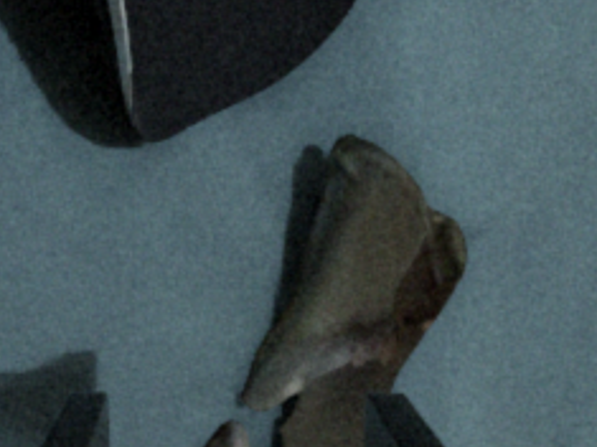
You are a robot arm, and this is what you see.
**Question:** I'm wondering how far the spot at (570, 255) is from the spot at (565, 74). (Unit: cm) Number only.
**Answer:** 11.5

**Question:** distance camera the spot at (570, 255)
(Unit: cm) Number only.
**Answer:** 46.8

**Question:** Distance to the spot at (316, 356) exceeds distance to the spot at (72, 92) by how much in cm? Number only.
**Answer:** 6.0

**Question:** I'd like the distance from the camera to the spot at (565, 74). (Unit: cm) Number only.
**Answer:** 44.0

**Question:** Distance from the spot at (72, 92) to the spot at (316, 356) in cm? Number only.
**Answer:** 13.0

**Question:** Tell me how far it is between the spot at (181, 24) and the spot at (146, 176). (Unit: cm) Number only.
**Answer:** 5.3

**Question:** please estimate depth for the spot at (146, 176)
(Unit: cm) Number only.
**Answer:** 21.7

